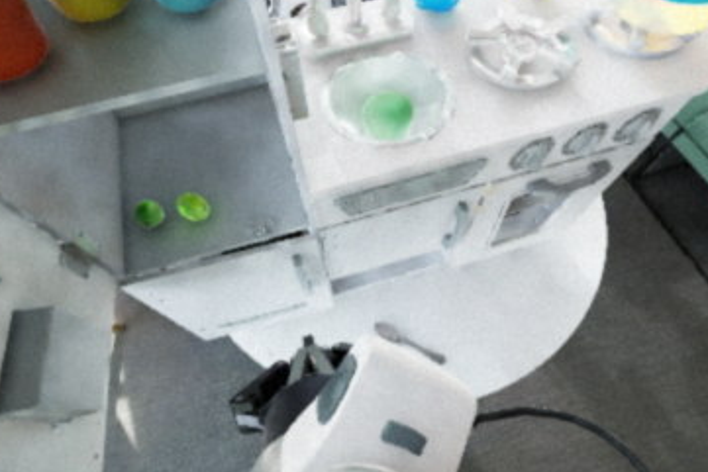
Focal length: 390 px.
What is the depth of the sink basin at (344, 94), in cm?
47.3
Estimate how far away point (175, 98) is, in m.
0.60
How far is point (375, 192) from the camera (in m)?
0.46
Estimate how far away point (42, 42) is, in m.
0.29
